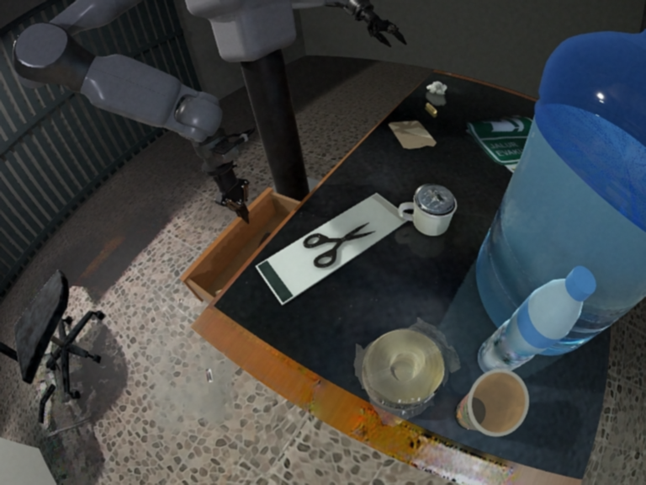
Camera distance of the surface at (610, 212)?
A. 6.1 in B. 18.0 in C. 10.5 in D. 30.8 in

A

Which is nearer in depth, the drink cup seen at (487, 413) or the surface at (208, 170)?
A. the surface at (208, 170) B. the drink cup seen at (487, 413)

B

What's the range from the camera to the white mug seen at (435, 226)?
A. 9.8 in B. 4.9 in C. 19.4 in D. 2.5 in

C

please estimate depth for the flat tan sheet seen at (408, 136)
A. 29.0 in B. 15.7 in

A

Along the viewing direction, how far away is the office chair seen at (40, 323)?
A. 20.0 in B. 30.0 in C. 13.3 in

B

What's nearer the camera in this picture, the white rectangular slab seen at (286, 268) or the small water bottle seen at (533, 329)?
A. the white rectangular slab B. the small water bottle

B

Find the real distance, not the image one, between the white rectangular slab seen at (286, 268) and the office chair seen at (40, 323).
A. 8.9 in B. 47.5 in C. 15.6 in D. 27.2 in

B

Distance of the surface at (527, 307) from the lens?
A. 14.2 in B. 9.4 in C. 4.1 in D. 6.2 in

B

